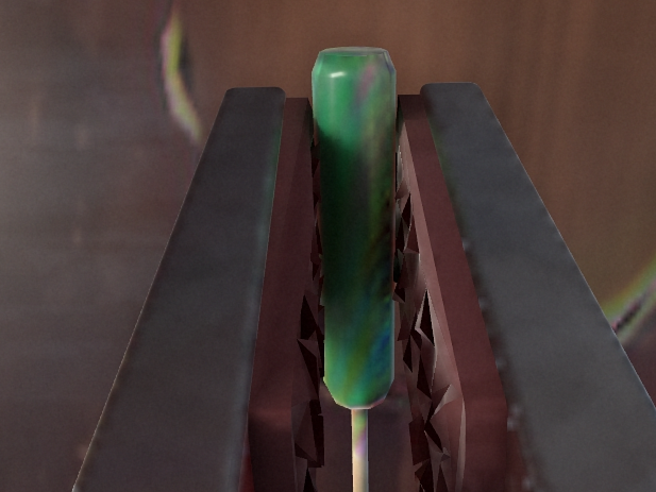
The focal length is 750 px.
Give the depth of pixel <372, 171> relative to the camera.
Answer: Roughly 62 mm.
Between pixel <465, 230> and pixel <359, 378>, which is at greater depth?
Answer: Pixel <359, 378>.
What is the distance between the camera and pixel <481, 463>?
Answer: Roughly 34 mm.
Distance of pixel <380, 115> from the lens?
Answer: Roughly 60 mm.
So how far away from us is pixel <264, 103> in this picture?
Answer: Roughly 64 mm.
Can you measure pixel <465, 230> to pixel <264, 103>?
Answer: Roughly 25 mm.
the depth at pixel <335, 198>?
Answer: Roughly 63 mm.
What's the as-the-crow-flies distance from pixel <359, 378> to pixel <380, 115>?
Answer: Roughly 25 mm.
